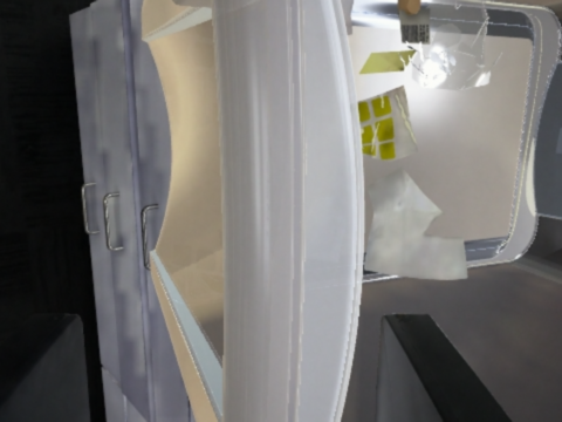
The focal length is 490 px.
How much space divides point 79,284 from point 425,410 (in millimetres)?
1247

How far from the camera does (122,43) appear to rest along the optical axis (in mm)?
777

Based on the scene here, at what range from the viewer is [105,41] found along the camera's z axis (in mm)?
826

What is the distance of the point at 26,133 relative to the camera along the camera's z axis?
41.45 inches

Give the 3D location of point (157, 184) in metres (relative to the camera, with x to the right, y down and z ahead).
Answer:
(-0.194, -0.041, 0.771)

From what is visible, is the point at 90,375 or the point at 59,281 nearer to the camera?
the point at 59,281

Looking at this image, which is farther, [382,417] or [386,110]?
[386,110]

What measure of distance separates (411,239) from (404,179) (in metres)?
0.055

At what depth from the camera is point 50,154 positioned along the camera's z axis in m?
1.093

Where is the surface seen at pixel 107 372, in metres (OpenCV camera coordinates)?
(-0.396, 0.366, 1.111)

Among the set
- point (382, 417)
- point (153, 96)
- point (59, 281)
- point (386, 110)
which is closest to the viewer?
point (382, 417)

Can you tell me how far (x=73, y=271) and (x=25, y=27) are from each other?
1.811ft

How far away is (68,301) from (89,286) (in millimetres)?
59

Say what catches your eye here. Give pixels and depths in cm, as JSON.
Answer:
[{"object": "large sheet", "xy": [386, 246], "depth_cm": 43.4}, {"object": "counter drawer", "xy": [128, 320], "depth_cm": 93.3}]

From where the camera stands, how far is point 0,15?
98.6cm

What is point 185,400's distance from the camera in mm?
803

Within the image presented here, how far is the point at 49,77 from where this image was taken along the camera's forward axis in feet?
3.499

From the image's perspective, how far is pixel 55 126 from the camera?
1.090 m
